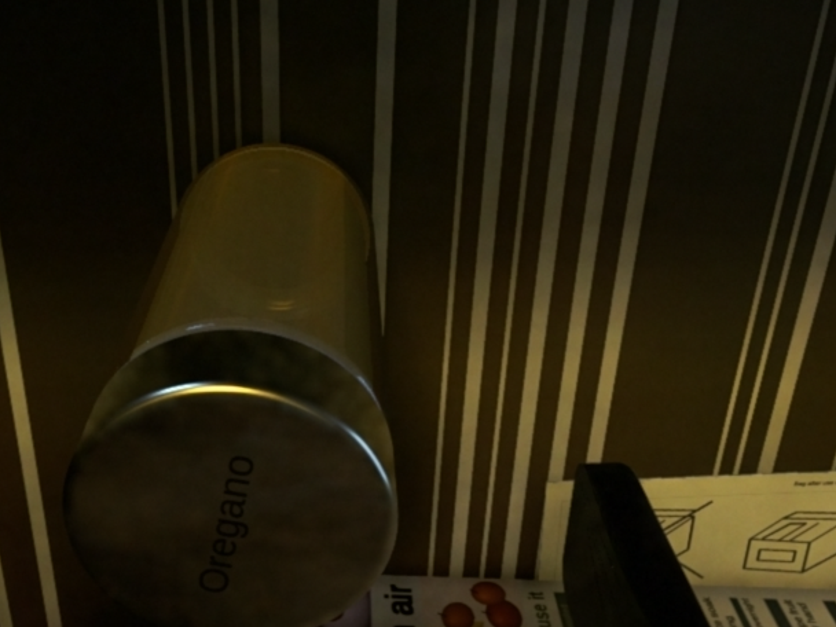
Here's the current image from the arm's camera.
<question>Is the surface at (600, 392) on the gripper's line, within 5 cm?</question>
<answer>No.</answer>
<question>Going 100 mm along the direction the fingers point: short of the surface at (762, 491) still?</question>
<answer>No.</answer>
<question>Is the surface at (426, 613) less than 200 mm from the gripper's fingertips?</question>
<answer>Yes.</answer>
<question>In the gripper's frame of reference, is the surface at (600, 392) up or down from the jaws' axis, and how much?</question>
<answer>Down by 4.4 cm.</answer>
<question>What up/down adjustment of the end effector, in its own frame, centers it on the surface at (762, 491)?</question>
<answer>Down by 7.3 cm.</answer>
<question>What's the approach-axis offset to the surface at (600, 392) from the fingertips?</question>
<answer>Approximately 7.5 cm.</answer>
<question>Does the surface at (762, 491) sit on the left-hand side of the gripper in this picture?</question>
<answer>No.</answer>
